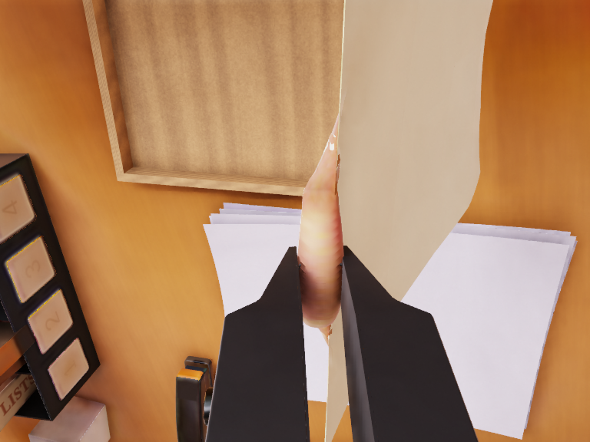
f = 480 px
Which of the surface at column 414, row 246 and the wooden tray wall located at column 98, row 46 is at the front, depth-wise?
surface at column 414, row 246
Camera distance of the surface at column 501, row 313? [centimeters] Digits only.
41.8
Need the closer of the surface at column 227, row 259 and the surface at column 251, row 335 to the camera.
surface at column 251, row 335
